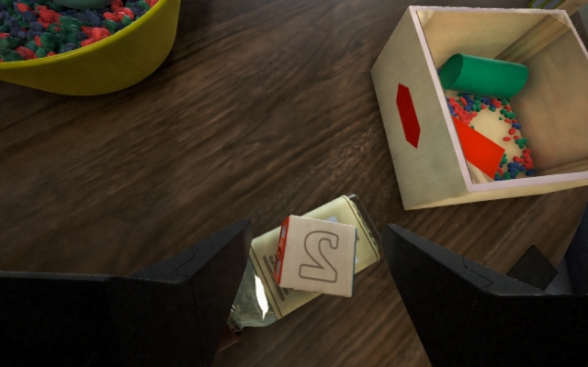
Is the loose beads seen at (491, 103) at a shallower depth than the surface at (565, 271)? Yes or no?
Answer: yes
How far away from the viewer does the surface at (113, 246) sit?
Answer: 6.1 inches
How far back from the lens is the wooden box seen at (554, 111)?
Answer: 7.5 inches
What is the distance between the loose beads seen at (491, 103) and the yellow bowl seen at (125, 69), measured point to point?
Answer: 11.7 inches
